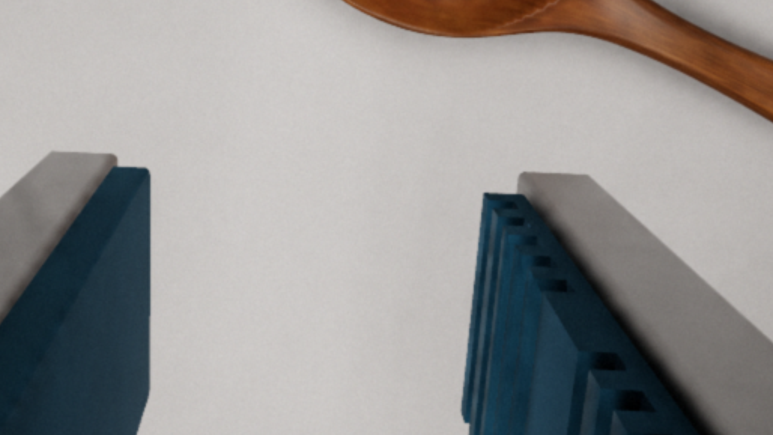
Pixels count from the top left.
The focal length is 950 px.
how to center the jaws on the point at column 731, row 295? left or right, up or down, how much
(Unit: centimetres) Just the number. Count right and down as positive. -> +9.7, +5.4
How far should the hand move laterally to line up with the point at column 0, row 54, in centimetres? Just the number. Use signs: + is right. -> -6.8
Give the depth of the point at column 0, row 54 relative to the camera. (Unit: centimetres) Just the number. -> 21.1
